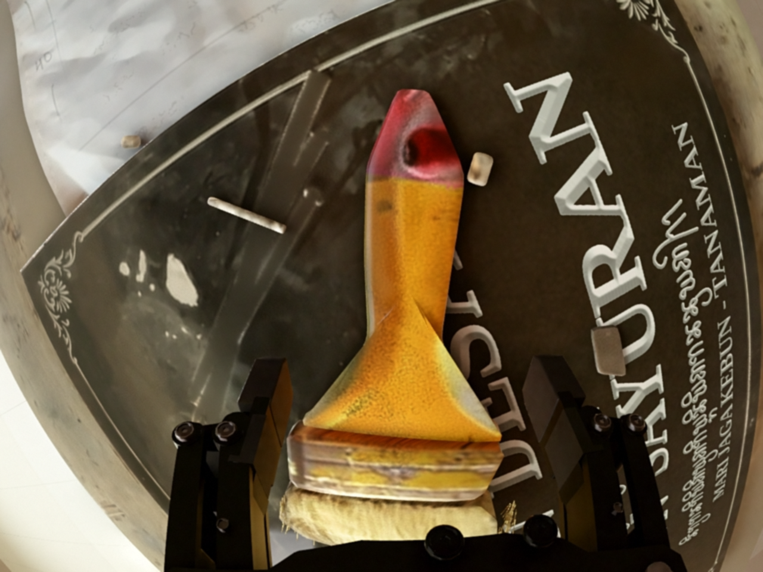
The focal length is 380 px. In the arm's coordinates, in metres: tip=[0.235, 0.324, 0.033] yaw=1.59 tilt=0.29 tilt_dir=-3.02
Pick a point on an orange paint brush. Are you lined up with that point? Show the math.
Orange paint brush: pixel (387, 437)
Spot straight below the gripper: (406, 326)
Error right in the picture ≈ -0.007 m
Error up in the picture ≈ -0.052 m
Picture right, in the arm's axes = (cos(yaw), sin(yaw)) = (cos(1.59), sin(1.59)) = (-0.019, 1.000)
Picture up, in the arm's axes = (-sin(yaw), cos(yaw)) = (-1.000, -0.019)
Move = error right × picture right + error up × picture up = -0.007 × (-0.019, 1.000) + (-0.052) × (-1.000, -0.019) = (0.052, -0.006) m
Goal = tip + move = (0.235, 0.324) + (0.052, -0.006) = (0.287, 0.318) m
Length of the move = √(0.052² + (-0.006)²) = 0.052 m
Lined up (within 0.02 m)? 0.052 ≥ 0.02, so no
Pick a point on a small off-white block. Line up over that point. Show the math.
Small off-white block: pixel (474, 173)
Spot straight below the gripper: (406, 326)
Error right in the picture ≈ 0.025 m
Error up in the picture ≈ 0.060 m
Picture right, in the arm's axes = (cos(yaw), sin(yaw)) = (cos(1.59), sin(1.59)) = (-0.019, 1.000)
Picture up, in the arm's axes = (-sin(yaw), cos(yaw)) = (-1.000, -0.019)
Move = error right × picture right + error up × picture up = 0.025 × (-0.019, 1.000) + 0.060 × (-1.000, -0.019) = (-0.060, 0.024) m
Goal = tip + move = (0.235, 0.324) + (-0.060, 0.024) = (0.175, 0.348) m
Length of the move = √((-0.060)² + 0.024²) = 0.065 m
Lined up before moving (within 0.02 m)? 0.065 ≥ 0.02, so no
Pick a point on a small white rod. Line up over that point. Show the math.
Small white rod: pixel (214, 203)
Spot straight below the gripper: (406, 326)
Error right in the picture ≈ -0.080 m
Error up in the picture ≈ 0.050 m
Picture right, in the arm's axes = (cos(yaw), sin(yaw)) = (cos(1.59), sin(1.59)) = (-0.019, 1.000)
Picture up, in the arm's axes = (-sin(yaw), cos(yaw)) = (-1.000, -0.019)
Move = error right × picture right + error up × picture up = -0.080 × (-0.019, 1.000) + 0.050 × (-1.000, -0.019) = (-0.048, -0.081) m
Goal = tip + move = (0.235, 0.324) + (-0.048, -0.081) = (0.187, 0.243) m
Length of the move = √((-0.048)² + (-0.081)²) = 0.094 m
Lined up before moving (within 0.02 m)? 0.094 ≥ 0.02, so no
